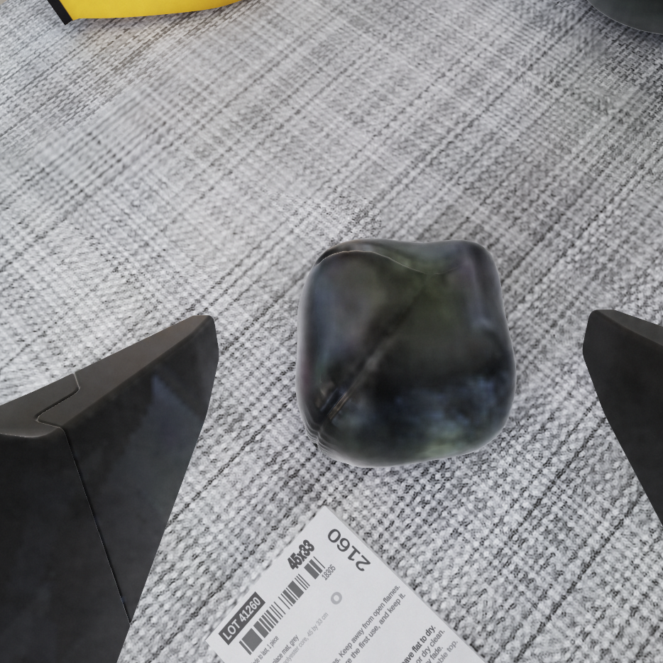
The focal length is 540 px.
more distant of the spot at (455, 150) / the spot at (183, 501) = spot at (455, 150)
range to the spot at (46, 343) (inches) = 7
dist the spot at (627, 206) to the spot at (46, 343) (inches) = 7
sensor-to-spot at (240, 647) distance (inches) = 5
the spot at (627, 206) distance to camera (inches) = 7
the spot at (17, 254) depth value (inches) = 7
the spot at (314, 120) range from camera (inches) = 8
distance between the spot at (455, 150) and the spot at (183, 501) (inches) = 6
